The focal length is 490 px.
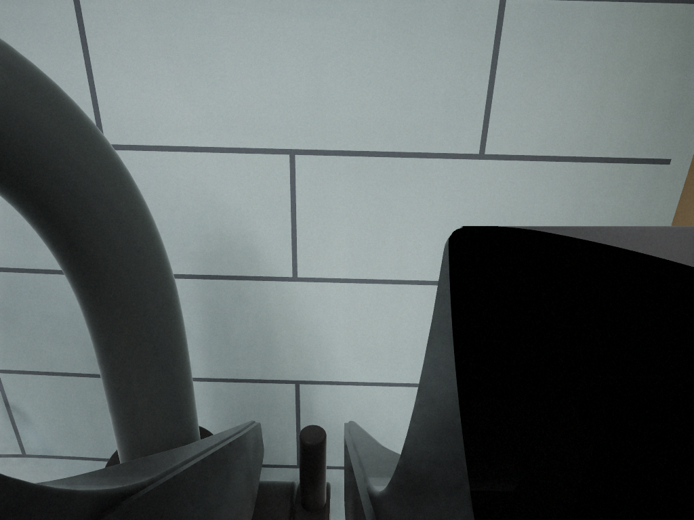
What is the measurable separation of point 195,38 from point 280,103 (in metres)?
0.03

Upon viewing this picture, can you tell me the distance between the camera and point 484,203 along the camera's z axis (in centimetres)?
13.3

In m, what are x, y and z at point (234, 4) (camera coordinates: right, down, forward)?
(-0.026, -0.060, 0.114)

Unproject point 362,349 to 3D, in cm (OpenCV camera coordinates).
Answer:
(0.5, 2.8, 15.3)

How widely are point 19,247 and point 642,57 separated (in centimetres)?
17.3

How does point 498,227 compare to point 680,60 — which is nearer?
point 498,227

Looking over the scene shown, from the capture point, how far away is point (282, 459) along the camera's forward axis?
0.17 meters

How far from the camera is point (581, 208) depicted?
0.437 feet

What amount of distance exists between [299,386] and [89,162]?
9.8 cm

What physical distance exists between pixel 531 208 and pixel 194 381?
4.59 inches

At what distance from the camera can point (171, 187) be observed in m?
0.13

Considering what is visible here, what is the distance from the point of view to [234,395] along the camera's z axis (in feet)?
0.53

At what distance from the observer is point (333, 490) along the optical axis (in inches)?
7.03

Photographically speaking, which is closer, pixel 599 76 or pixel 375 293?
pixel 599 76

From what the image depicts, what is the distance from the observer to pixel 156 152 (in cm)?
12.8

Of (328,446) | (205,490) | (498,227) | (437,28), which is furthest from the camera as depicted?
(328,446)

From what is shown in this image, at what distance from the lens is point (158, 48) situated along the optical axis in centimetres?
11.8
